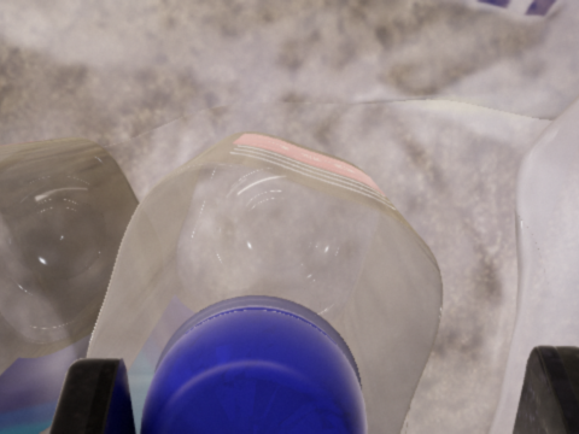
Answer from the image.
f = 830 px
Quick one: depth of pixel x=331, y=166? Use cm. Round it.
About 22 centimetres from the camera.

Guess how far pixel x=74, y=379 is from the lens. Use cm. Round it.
Maybe 10 centimetres.

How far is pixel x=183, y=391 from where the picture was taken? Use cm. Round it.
Pixel x=183, y=391 sits about 10 centimetres away.

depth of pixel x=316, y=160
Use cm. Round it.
Estimated at 22 centimetres.

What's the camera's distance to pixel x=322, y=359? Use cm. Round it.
The depth is 11 centimetres.

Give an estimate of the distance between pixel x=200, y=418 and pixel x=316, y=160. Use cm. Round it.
Roughly 12 centimetres.

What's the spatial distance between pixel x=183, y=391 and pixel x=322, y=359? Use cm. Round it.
Close to 2 centimetres.

